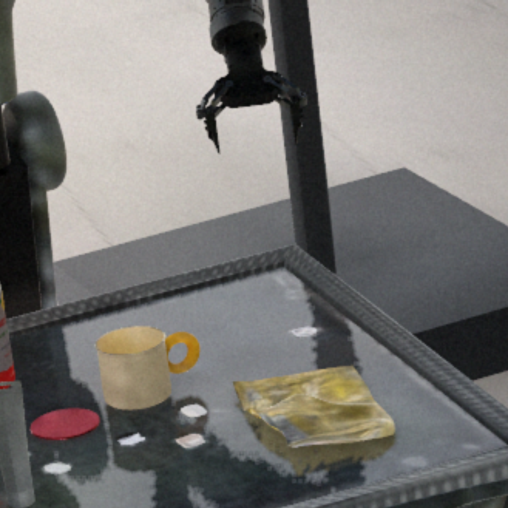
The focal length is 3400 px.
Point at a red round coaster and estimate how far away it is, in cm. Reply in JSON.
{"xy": [50, 430], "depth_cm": 437.1}
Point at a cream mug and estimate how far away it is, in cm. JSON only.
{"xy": [127, 375], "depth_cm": 437.5}
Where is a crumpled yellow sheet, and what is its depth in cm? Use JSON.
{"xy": [298, 405], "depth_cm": 429.8}
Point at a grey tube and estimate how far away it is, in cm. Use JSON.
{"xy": [16, 470], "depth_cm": 415.5}
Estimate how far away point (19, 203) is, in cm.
471.3
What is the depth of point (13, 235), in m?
4.735
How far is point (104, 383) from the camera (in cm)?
440.6
